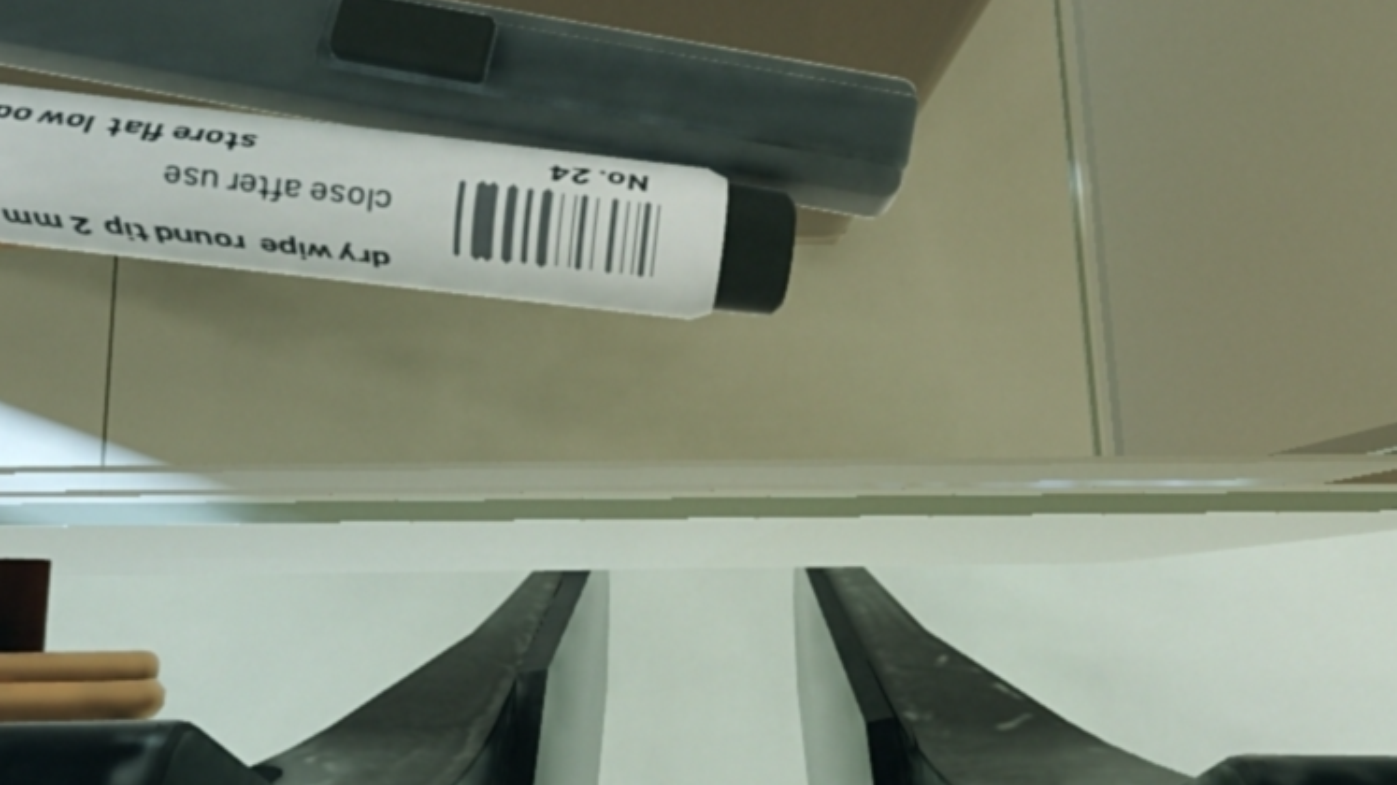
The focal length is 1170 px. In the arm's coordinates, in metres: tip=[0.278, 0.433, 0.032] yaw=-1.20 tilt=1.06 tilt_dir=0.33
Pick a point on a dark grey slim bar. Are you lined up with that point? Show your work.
Dark grey slim bar: pixel (462, 71)
Spot straight below the gripper: (651, 580)
Gap right in the image: about -0.025 m
Gap up in the image: about 0.042 m
Image right, in the arm's axes = (cos(yaw), sin(yaw)) = (cos(-1.20), sin(-1.20)) = (0.362, -0.932)
Image up, in the arm's axes = (-sin(yaw), cos(yaw)) = (0.932, 0.362)
Move = gap right * image right + gap up * image up = -0.025 * (0.362, -0.932) + 0.042 * (0.932, 0.362) = (0.030, 0.039) m
New position = tip + move = (0.278, 0.433) + (0.030, 0.039) = (0.308, 0.472) m
Length of the move = sqrt(0.030^2 + 0.039^2) = 0.049 m
Lined up (within 0.02 m)? 0.049 >= 0.02, so no
